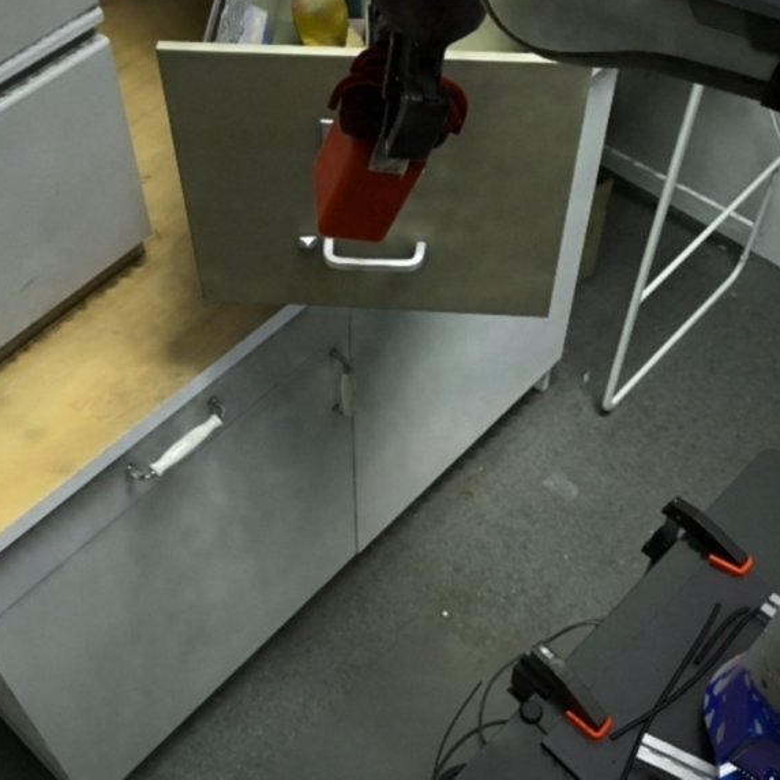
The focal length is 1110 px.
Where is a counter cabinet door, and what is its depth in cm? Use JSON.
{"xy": [266, 535], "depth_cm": 166.0}
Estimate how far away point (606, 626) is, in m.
1.174
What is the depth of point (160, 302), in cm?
130.8
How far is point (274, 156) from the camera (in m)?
0.975
